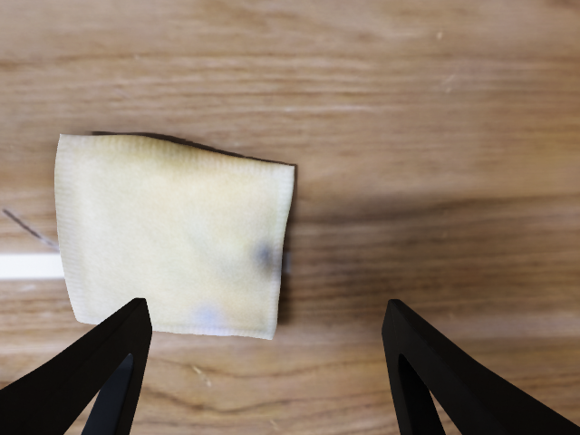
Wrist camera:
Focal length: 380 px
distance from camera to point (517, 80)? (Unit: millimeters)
around 183mm
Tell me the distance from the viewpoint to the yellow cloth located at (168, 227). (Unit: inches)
around 6.5in
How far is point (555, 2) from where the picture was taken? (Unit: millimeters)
around 180mm
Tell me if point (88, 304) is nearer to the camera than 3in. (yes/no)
no
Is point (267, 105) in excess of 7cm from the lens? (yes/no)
yes
